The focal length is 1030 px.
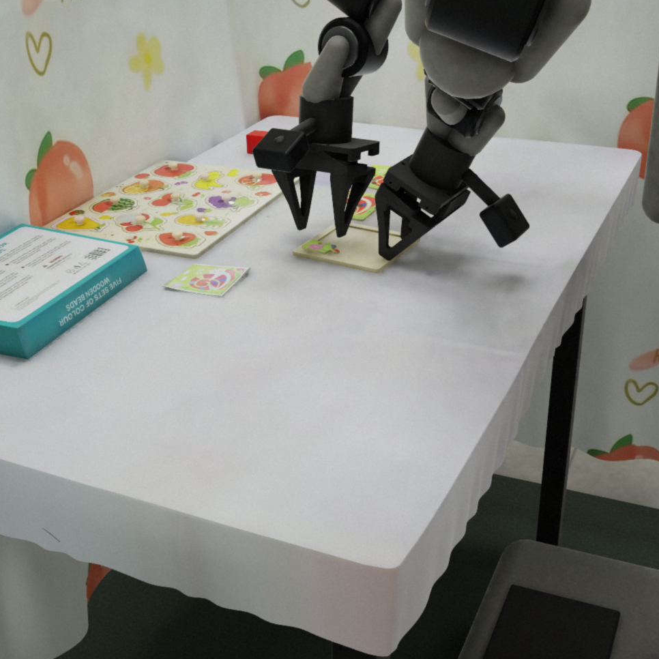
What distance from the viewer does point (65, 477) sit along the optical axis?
2.478 feet

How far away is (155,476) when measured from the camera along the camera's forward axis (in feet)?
2.476

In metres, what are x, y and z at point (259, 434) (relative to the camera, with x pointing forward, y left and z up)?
(0.803, 0.054, -0.082)

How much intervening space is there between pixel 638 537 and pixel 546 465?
33.5 centimetres

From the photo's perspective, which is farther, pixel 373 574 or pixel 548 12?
pixel 373 574

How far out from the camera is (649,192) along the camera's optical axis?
955mm

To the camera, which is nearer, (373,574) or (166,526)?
(373,574)

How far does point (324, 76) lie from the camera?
3.400 feet

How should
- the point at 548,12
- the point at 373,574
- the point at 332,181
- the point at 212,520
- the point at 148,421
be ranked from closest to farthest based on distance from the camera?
the point at 548,12, the point at 373,574, the point at 212,520, the point at 148,421, the point at 332,181

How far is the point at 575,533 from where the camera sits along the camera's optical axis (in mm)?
1859

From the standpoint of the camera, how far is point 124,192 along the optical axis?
1.303 meters

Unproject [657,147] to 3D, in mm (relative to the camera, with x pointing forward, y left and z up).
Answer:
(933, -296, 164)

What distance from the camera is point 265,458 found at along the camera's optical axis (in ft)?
2.537

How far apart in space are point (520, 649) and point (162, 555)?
0.724 m

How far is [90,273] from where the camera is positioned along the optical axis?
1.010 meters

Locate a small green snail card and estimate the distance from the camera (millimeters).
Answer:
[207, 274], 1079 millimeters

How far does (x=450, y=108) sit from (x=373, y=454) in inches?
12.98

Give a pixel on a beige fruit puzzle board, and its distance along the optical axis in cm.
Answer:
[274, 192], 129.4 cm

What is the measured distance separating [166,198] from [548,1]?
2.465 ft
